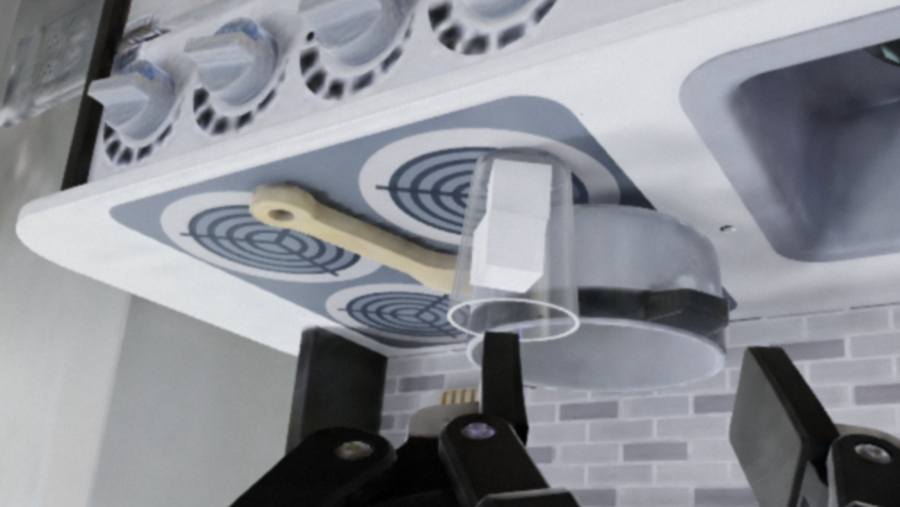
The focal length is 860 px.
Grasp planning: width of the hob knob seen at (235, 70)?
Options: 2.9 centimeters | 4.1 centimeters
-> 4.1 centimeters
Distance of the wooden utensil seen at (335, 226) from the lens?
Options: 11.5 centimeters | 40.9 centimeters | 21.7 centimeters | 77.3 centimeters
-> 40.9 centimeters
